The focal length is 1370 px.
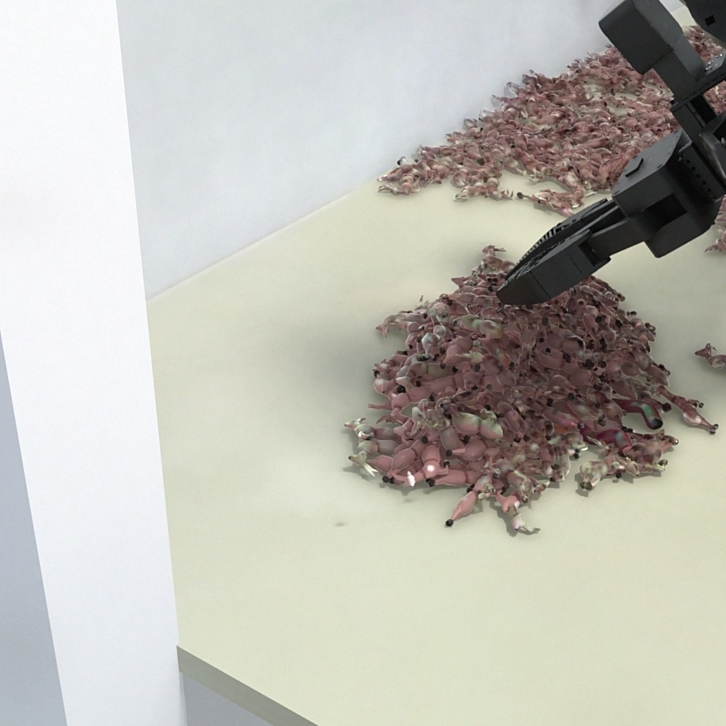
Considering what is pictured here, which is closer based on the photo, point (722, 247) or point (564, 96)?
point (722, 247)

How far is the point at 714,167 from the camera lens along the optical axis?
85.1cm

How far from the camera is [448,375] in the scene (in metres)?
1.014

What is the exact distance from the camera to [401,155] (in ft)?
4.447

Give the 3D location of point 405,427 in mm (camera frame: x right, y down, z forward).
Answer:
(30, 46, 964)

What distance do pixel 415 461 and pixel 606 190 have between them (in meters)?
0.476

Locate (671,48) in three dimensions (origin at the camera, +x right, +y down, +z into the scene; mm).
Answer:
(198, -202, 877)

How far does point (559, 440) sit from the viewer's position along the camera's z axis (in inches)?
37.99

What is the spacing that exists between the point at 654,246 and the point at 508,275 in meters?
0.140

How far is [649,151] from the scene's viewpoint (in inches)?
37.92

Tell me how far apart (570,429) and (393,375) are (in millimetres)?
146

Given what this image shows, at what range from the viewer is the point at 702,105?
36.43 inches

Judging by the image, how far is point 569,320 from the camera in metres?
1.051

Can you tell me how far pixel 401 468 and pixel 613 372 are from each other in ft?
0.651

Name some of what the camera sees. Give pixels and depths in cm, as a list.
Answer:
- animal figurine [690,408]: 100.9 cm

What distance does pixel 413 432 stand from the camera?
3.047 ft

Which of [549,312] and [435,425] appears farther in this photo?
[549,312]

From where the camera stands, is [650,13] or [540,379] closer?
[650,13]
